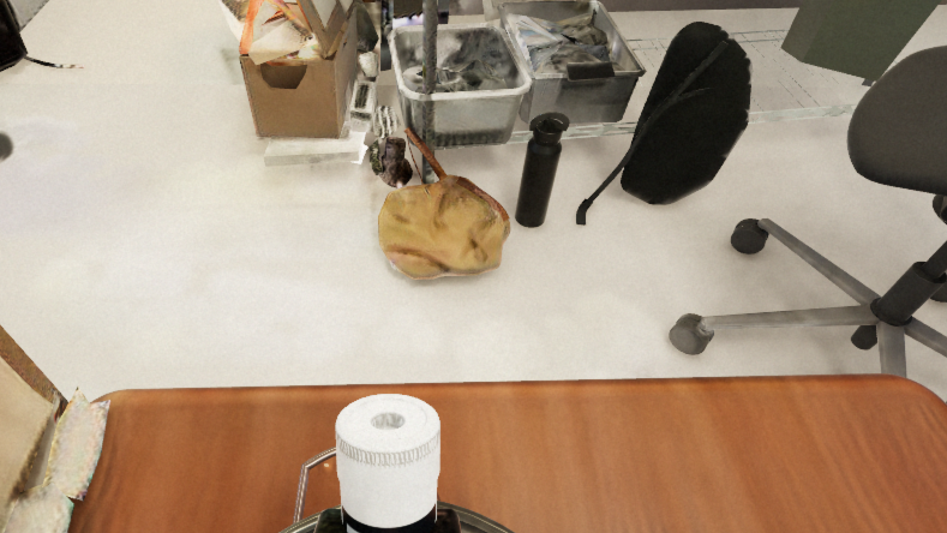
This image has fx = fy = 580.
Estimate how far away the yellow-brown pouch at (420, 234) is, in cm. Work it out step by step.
True span ≈ 26.2 cm
Edges: (392, 267), (468, 178)
Span in pixels = √((468 − 392)² + (267 − 178)²) = 117 px
Depth = focal length × true span ÷ span in pixels = 580 × 26.2 ÷ 117 = 129.9 cm
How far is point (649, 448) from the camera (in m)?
0.22
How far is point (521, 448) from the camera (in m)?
0.22
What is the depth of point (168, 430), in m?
0.22
